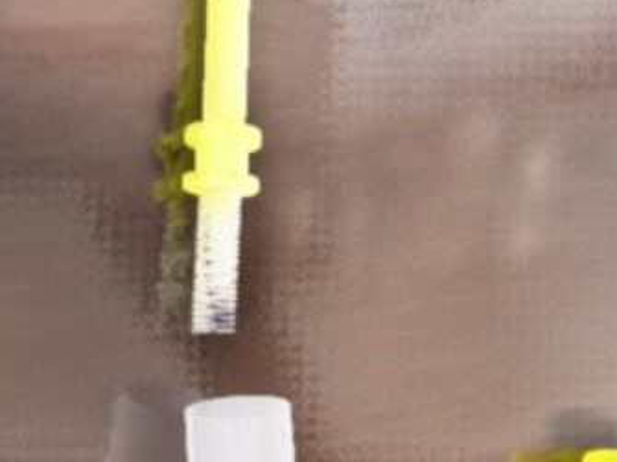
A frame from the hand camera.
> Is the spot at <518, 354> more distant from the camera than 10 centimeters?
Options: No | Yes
Yes
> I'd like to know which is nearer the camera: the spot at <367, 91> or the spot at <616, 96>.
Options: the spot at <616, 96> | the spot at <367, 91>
the spot at <367, 91>
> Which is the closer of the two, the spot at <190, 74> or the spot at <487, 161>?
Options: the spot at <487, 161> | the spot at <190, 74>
the spot at <190, 74>
